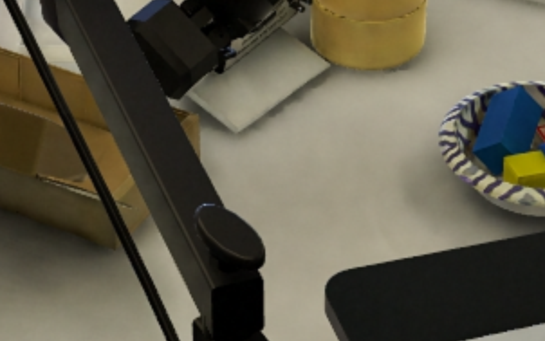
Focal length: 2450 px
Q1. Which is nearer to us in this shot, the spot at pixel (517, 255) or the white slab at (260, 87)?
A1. the spot at pixel (517, 255)

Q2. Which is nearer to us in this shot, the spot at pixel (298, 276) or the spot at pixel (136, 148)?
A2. the spot at pixel (136, 148)

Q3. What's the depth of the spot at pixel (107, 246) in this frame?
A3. ~1.77m

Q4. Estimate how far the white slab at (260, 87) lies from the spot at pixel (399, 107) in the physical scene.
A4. ~0.11m

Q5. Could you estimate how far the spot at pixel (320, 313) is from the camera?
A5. ~1.72m

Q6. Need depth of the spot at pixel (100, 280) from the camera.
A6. ~1.75m

